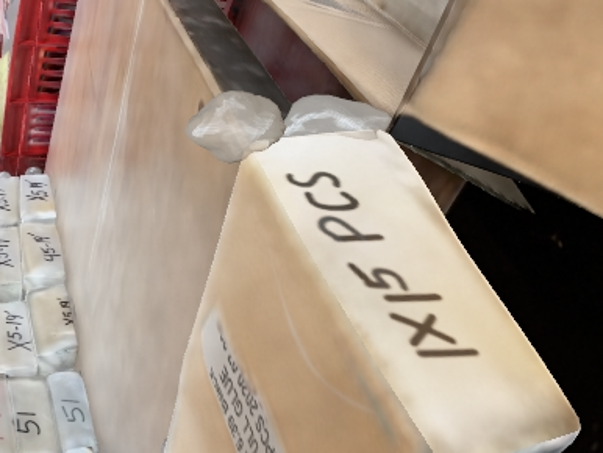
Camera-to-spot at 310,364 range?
0.111m
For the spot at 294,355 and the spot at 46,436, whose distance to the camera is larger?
the spot at 46,436
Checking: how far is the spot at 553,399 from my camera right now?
0.100m
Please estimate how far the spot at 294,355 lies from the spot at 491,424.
0.043m
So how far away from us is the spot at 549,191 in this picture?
0.208m
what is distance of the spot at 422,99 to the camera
0.203m
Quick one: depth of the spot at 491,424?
0.090m
